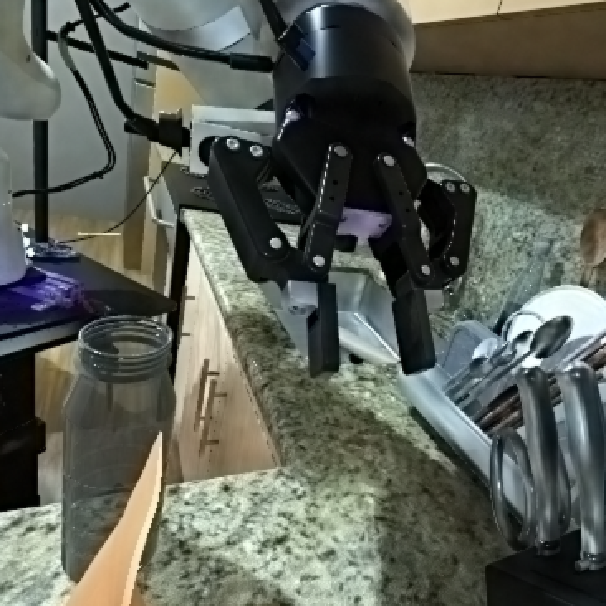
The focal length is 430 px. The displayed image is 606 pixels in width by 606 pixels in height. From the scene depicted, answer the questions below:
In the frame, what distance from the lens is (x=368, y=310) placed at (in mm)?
1288

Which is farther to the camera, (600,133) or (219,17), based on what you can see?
(600,133)

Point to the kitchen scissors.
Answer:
(507,431)

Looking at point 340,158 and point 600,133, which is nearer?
point 340,158

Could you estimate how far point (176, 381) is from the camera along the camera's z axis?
1657mm

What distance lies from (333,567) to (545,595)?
0.234 m

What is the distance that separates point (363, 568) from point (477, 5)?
837 mm

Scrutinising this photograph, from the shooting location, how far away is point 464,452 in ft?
1.630

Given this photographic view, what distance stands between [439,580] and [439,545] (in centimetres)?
4.0

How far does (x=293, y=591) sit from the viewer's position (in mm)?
370

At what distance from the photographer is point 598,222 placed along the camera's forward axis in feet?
2.250

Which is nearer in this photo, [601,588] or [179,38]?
[601,588]

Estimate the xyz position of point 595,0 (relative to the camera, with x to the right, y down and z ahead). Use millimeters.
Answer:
(370, -381, 487)

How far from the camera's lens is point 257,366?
2.249ft

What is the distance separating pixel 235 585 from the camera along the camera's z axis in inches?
14.60

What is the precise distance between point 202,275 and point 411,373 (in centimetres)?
112.7

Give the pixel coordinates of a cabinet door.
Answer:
(247, 434)

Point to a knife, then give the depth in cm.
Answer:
[530,378], 25.7 cm

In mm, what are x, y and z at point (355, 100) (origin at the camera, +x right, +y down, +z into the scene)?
(27, -96, 203)

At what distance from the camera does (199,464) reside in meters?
1.186
